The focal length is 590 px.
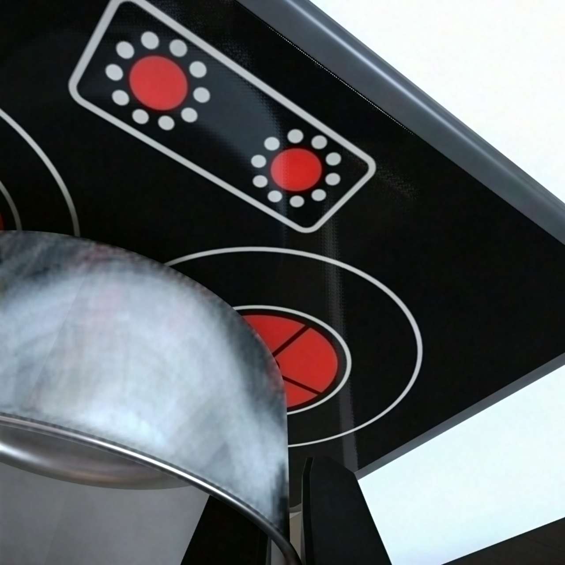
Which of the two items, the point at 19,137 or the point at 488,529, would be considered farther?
the point at 488,529

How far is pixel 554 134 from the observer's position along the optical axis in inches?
5.43

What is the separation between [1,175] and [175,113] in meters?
0.047

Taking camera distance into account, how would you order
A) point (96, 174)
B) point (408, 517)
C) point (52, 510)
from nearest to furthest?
point (96, 174) → point (52, 510) → point (408, 517)

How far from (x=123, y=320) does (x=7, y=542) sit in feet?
0.363

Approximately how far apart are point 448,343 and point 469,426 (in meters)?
0.061

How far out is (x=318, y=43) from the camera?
0.390ft

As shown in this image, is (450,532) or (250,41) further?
(450,532)

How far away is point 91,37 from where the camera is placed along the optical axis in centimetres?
11.8

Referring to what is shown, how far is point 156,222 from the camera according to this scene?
151mm

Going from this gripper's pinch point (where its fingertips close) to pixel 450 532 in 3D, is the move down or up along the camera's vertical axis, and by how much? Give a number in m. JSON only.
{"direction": "down", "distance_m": 0.080}

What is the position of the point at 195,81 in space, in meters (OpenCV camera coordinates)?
(-0.018, -0.043, 0.124)

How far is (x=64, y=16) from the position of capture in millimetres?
115

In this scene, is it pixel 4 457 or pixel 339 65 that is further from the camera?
pixel 4 457

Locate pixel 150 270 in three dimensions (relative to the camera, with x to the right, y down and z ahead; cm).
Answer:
(-2.7, -0.2, 11.9)

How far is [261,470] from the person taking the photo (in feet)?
0.369

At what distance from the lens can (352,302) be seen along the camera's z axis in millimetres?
173

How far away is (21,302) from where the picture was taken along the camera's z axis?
102 mm

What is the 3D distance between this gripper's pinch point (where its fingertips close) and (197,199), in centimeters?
7.4

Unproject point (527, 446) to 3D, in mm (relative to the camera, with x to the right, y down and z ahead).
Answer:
(101, 68, 241)

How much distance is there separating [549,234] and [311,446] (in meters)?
0.125

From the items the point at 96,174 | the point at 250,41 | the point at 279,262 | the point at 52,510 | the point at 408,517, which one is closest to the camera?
the point at 250,41

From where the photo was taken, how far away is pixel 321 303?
17.3cm

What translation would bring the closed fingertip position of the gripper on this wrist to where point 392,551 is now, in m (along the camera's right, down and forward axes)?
(0.059, 0.098, 0.181)

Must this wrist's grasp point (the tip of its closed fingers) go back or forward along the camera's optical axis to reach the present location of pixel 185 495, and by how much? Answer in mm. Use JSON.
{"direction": "forward", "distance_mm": 45}

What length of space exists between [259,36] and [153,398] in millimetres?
73

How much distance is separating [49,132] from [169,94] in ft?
0.099
